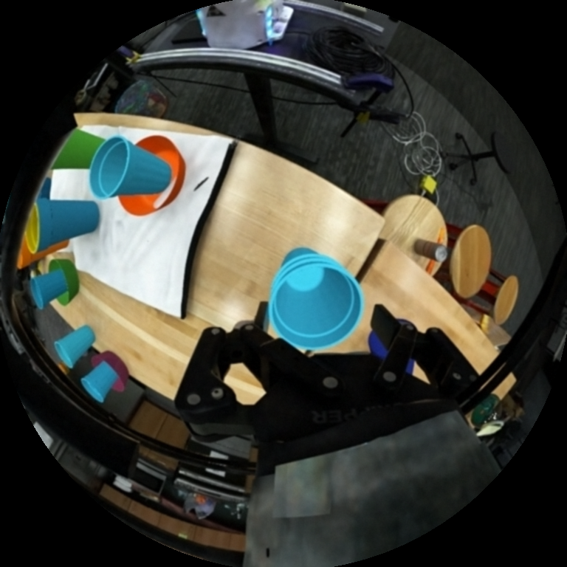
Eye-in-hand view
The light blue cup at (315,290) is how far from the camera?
25.6 cm
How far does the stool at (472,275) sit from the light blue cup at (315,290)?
86.0 cm
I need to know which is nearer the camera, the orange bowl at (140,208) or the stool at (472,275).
the orange bowl
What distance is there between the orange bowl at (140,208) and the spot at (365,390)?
34.0 cm
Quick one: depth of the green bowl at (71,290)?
27.1 cm
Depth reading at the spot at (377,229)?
27.1 cm
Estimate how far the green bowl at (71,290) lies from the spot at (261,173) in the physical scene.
49.2 cm
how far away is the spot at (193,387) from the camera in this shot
6.4 cm
